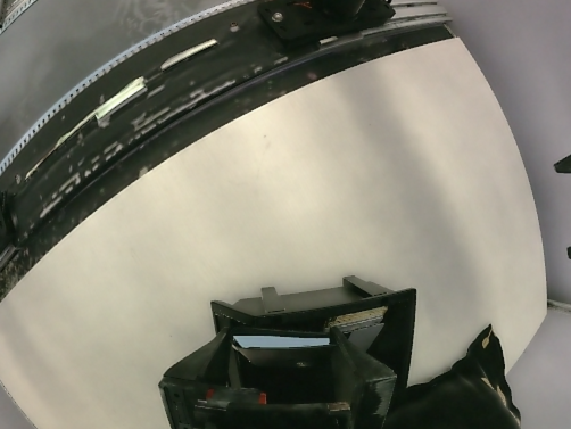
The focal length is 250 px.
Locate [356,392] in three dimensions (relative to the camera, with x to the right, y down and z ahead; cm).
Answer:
(4.2, 10.4, 11.8)

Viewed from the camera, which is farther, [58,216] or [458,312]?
[458,312]

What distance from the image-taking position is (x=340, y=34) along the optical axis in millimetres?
268

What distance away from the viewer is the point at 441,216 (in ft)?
0.949

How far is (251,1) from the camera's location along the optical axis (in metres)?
0.250

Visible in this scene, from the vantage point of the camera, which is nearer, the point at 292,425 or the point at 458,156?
the point at 292,425

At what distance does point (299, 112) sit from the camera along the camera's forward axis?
0.260 metres

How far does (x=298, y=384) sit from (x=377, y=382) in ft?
0.491

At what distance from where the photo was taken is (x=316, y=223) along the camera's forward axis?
0.262m

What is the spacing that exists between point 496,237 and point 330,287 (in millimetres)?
307

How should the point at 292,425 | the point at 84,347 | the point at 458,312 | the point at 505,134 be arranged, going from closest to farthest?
1. the point at 292,425
2. the point at 84,347
3. the point at 458,312
4. the point at 505,134

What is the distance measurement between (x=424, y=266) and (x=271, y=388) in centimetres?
23.5

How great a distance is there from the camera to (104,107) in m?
0.217

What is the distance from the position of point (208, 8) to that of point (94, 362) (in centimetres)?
48.5

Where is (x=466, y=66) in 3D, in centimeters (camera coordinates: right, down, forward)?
(32.6, -26.4, 31.1)

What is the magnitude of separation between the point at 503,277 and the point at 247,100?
0.494 m

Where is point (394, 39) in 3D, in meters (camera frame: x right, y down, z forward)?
(0.170, -0.272, 0.299)

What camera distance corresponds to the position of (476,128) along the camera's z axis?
30.7 cm

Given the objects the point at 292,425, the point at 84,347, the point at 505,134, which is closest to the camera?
the point at 292,425

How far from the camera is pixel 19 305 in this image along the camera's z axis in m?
0.195

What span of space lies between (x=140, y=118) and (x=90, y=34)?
0.193 meters

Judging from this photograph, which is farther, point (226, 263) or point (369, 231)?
point (369, 231)

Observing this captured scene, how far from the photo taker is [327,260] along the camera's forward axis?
0.263m
